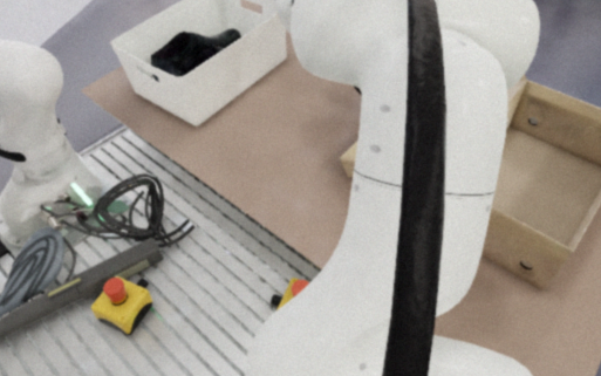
> Tell me how far into the scene the emergency stop button at (128, 302) sits, measured from the camera. Reply in plain English.
Roughly 80.8 centimeters.
> Tell me how far into the scene point (223, 316) sits, measured from the camera. Reply in plain English.
Roughly 83.8 centimeters.
> Tell me how far into the scene the white plastic storage box at (192, 96) sits, measured from the camera. Reply in plain English.
Roughly 93.9 centimeters.
> Tell me how far into the scene the dark grey bar at (131, 265) sits, measured from the camera. Reply in plain English.
Roughly 87.5 centimeters.
